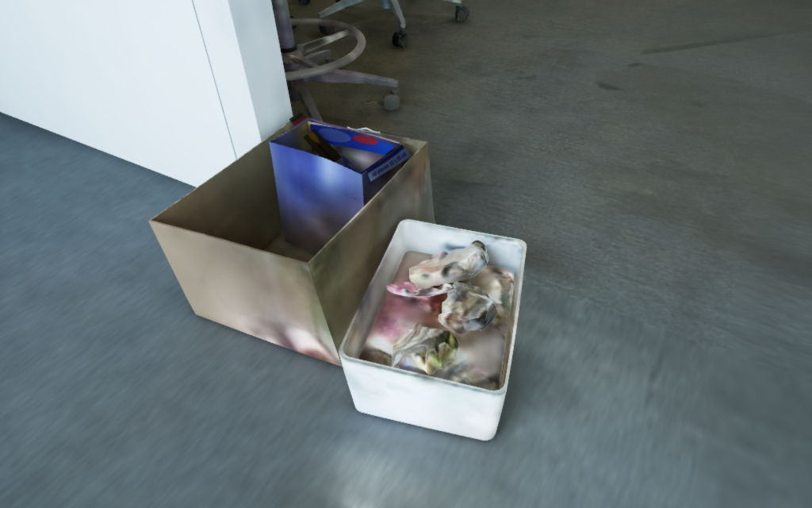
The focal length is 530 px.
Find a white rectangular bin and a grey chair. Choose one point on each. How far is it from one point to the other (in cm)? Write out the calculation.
White rectangular bin: at (440, 348), depth ≈ 85.8 cm
Grey chair: at (298, 75), depth ≈ 152.6 cm
Gap in the image plane ≈ 75.4 cm
Depth gap = 152.6 - 85.8 = 66.8 cm
Straight-line distance = √(gap in the image plane² + depth gap²) = √(75.4² + 66.8²) = 100.7 cm
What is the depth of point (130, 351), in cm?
109.6
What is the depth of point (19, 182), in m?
1.595
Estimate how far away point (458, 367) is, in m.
0.918
